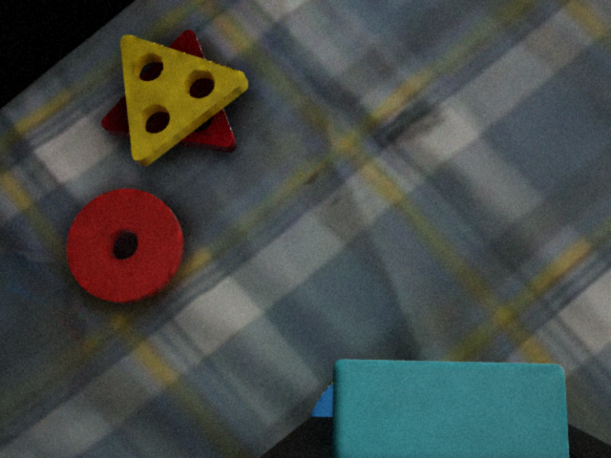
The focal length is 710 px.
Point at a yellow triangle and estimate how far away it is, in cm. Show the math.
Pixel: (137, 52)
Edges: (126, 101), (247, 89)
Apparent size = sqrt((247 - 126)^2 + (101 - 89)^2) = 122 px
Actual size ≈ 4.7 cm
Depth = focal length * actual size / apparent size = 710 * 4.7 / 122 = 27.4 cm
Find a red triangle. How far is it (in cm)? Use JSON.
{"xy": [217, 135], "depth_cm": 27.6}
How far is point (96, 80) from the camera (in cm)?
29.4
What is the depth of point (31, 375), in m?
0.27
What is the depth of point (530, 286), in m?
0.26
